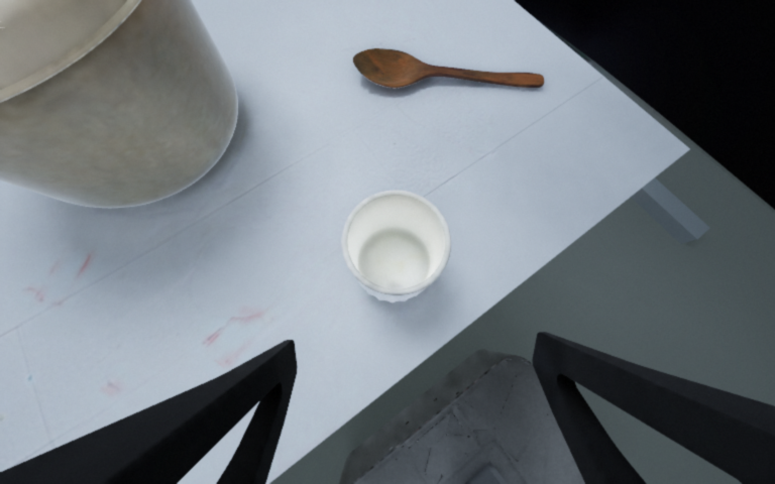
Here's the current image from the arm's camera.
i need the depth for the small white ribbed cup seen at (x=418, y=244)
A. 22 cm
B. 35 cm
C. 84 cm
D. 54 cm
A
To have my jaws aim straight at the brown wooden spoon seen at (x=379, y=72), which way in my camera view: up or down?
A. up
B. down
A
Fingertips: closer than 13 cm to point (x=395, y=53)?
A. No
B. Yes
A
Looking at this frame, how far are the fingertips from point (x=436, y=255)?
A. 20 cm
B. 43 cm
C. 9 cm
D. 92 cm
C
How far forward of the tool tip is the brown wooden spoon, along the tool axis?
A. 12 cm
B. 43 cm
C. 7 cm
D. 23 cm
D
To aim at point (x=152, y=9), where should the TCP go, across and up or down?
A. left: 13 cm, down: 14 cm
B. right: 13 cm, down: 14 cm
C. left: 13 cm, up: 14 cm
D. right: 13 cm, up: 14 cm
C
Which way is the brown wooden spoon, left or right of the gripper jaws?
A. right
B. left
B
